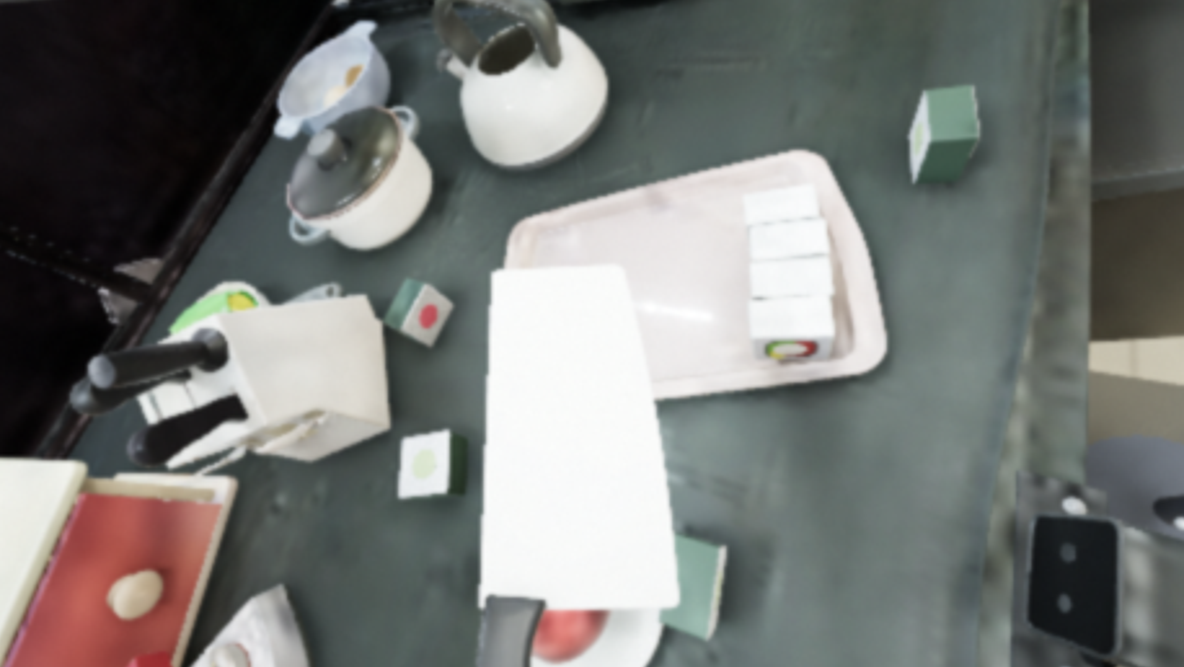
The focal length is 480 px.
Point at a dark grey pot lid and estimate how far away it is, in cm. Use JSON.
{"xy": [329, 156], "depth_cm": 38.6}
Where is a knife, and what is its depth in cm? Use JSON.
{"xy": [575, 520], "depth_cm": 13.2}
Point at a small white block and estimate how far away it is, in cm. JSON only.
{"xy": [818, 277], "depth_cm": 24.2}
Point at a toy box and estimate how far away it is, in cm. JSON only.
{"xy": [60, 585], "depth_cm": 27.7}
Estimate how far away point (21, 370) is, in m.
0.46
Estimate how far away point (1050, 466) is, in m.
0.21
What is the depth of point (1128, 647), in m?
0.15
